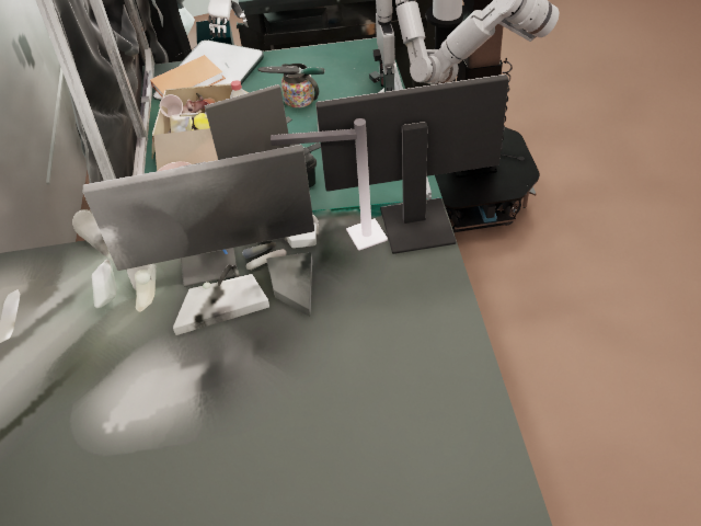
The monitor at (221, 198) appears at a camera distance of 6.8 feet.
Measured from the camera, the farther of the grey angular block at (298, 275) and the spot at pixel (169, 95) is the spot at pixel (169, 95).
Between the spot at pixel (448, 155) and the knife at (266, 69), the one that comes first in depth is the spot at pixel (448, 155).
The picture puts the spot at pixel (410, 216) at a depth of 7.8 feet.
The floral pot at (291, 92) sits 9.1 feet from the camera.
